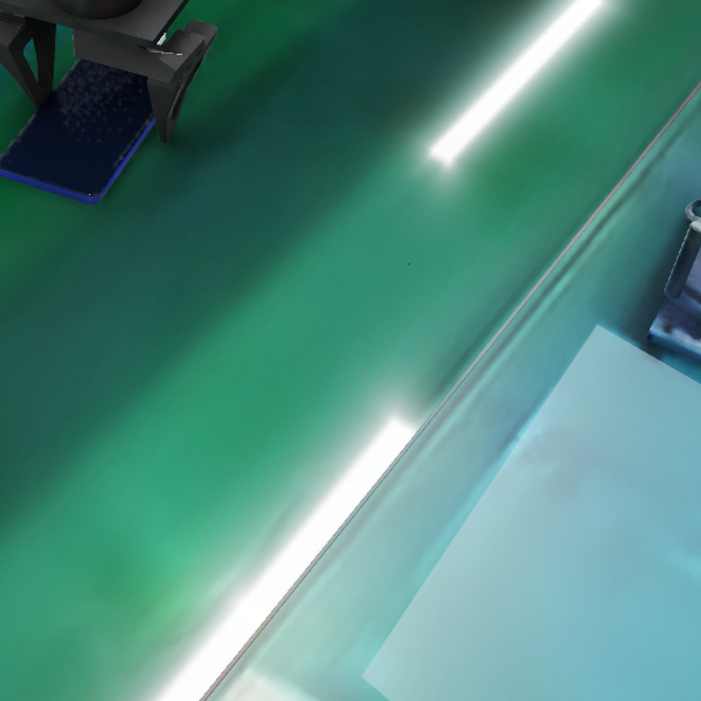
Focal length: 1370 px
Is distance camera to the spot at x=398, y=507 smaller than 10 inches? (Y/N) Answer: N.
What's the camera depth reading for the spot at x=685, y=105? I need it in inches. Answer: 38.5 inches.
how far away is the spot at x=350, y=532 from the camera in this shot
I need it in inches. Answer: 28.1 inches.
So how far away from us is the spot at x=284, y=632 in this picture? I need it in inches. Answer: 26.4 inches.
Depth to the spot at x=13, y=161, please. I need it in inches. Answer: 33.8 inches.
